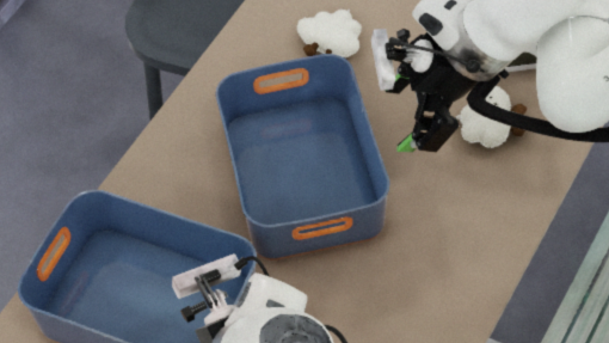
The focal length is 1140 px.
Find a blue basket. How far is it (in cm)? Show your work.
Pixel: (283, 184)
Edge pixels: (234, 172), (374, 139)
Size in pixels = sqrt((374 - 234)^2 + (172 - 139)^2) = 144 px
Actual size ≈ 21.5 cm
Depth = focal length * actual size / size in pixels = 1140 * 21.5 / 144 = 170.2 cm
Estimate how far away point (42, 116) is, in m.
2.930
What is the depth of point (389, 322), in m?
1.506
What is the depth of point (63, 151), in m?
2.861
